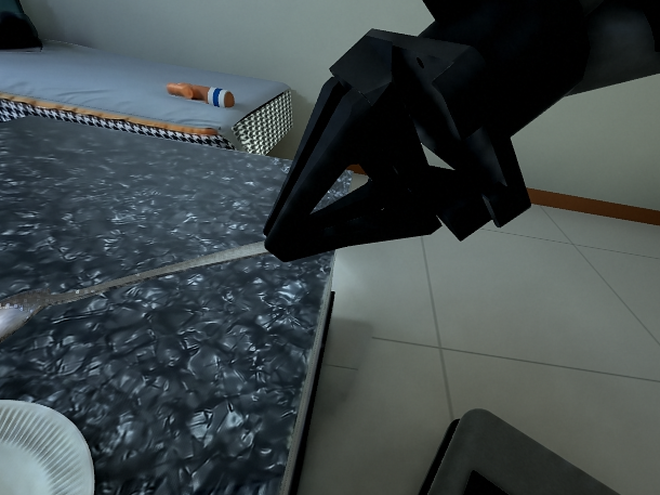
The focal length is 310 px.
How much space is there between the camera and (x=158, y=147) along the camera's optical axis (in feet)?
2.287

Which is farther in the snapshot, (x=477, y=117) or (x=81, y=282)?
(x=81, y=282)

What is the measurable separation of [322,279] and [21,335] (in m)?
0.284

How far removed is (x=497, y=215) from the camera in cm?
11.2

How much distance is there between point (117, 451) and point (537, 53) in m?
0.327

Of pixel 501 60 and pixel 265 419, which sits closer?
pixel 501 60

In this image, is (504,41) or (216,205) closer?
(504,41)

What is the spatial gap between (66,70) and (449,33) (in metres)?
1.683

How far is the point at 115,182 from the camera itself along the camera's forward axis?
1.820 ft

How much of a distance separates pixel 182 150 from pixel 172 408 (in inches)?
22.93

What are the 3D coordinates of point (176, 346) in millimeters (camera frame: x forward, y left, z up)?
(302, 140, -94)

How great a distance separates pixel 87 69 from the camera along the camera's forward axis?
139.3 centimetres

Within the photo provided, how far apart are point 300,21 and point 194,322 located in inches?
66.57

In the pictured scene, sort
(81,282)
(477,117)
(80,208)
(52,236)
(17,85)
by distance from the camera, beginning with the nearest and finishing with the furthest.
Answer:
(477,117) < (81,282) < (52,236) < (80,208) < (17,85)

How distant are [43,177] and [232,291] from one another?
408mm

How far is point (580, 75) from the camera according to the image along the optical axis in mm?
115

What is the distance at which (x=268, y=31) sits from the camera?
1632 millimetres

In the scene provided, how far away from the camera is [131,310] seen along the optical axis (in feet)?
1.095

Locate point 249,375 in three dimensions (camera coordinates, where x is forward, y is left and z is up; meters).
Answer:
(0.281, 0.070, -0.116)

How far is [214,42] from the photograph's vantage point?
170.0 centimetres

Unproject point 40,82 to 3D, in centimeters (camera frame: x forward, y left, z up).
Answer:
(117.3, 93.3, 52.7)

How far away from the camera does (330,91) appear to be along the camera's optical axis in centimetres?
13.7

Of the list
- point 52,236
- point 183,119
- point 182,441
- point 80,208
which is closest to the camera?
point 182,441
